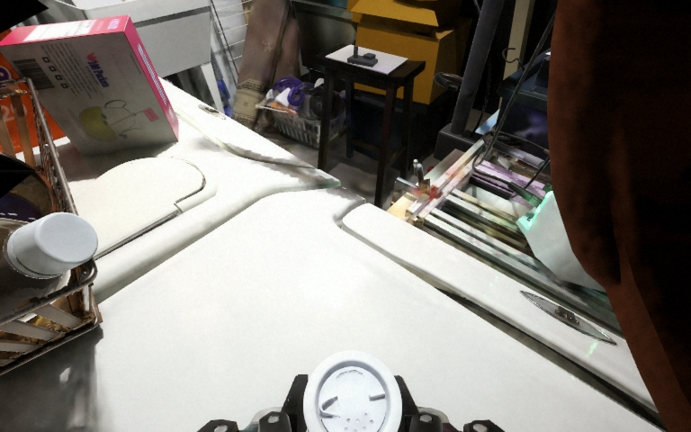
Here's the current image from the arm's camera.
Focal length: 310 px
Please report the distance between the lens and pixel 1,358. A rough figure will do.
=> Around 21 cm.
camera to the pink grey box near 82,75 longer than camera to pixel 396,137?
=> No
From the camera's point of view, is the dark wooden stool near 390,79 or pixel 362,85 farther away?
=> I think pixel 362,85.
